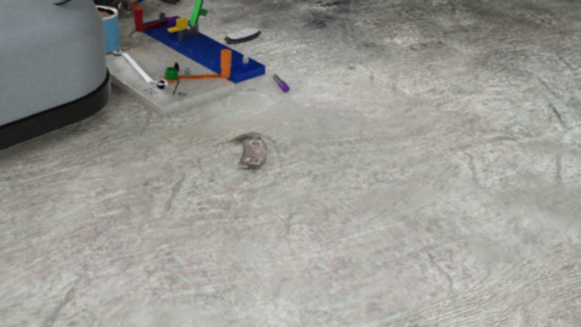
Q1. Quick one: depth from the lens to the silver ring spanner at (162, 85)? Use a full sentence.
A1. The depth of the silver ring spanner at (162, 85) is 1483 millimetres.

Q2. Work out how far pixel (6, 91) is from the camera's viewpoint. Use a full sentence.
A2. From the look of it, pixel (6, 91) is 1149 millimetres from the camera.

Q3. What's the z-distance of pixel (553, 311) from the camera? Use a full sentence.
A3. Pixel (553, 311) lies at roughly 1021 millimetres from the camera.

